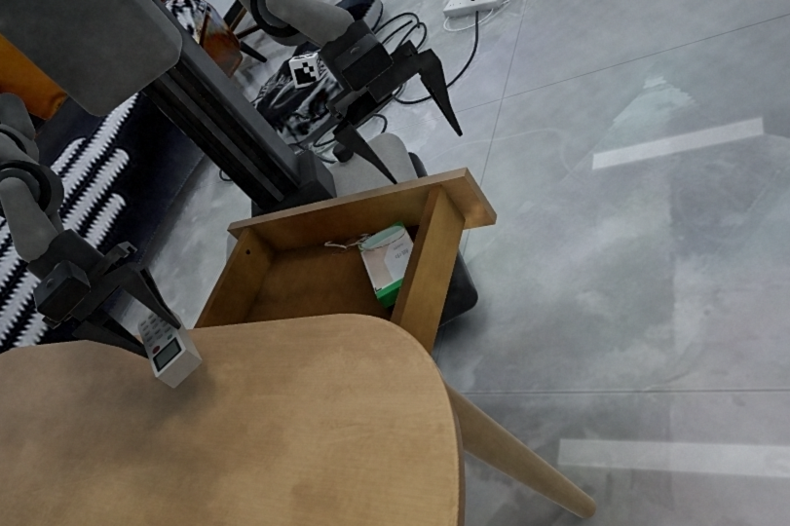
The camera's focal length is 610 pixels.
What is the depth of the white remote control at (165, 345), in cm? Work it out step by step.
True size ≈ 4.5 cm
Endpoints: (148, 354), (188, 334)
Apparent size = √((188 - 148)² + (354 - 334)²) = 45 px
Depth = focal length × true size / apparent size = 610 × 4.5 / 45 = 61.0 cm
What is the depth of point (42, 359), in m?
0.893
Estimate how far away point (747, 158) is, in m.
1.027
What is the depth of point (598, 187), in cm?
116.1
